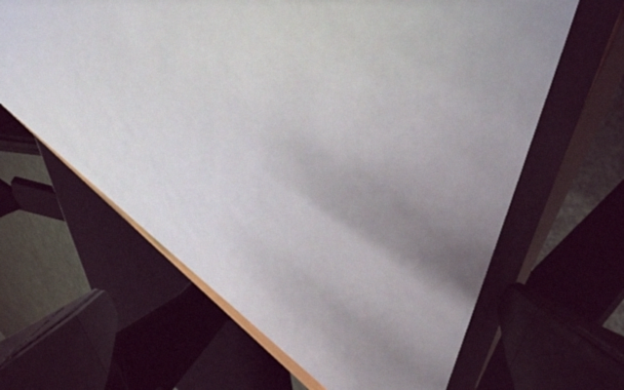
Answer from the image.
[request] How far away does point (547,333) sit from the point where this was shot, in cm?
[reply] Around 12 cm.
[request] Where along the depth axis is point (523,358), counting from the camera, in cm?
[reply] The camera is 13 cm from point (523,358).
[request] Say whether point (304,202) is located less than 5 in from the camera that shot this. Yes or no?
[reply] No.
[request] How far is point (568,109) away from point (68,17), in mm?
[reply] Somewhere around 165 mm.
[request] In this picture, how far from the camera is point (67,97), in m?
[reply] About 0.25 m.
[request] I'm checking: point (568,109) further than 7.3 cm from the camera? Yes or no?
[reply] Yes.
